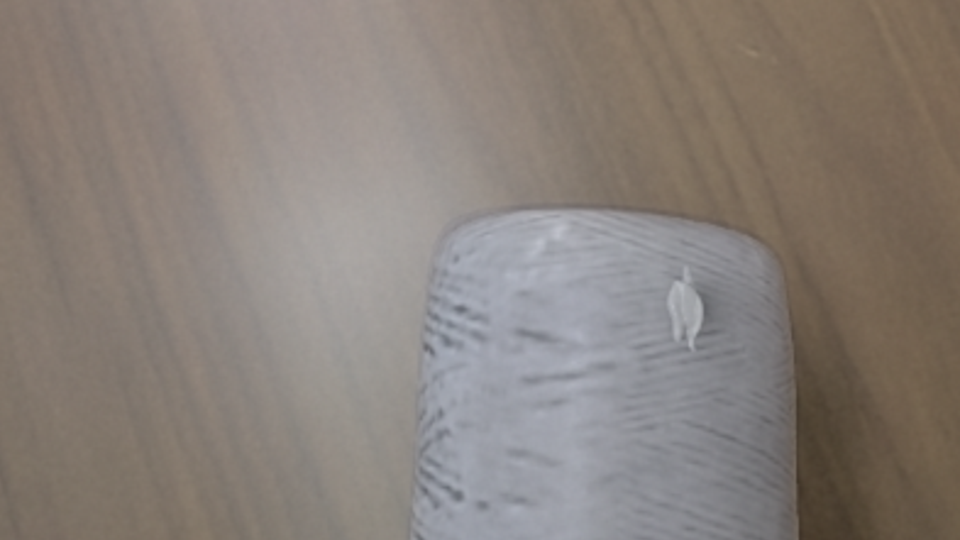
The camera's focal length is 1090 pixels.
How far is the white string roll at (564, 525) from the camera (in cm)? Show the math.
Real size ≈ 4.6 cm
Edges: (408, 525), (800, 525)
Size in the image = 800 - 408 = 392 px
Distance = focal length · real size / size in the image = 1090 · 4.6 / 392 = 12.8 cm
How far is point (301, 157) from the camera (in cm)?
22.8
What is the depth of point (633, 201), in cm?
22.5
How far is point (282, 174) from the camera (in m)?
0.23
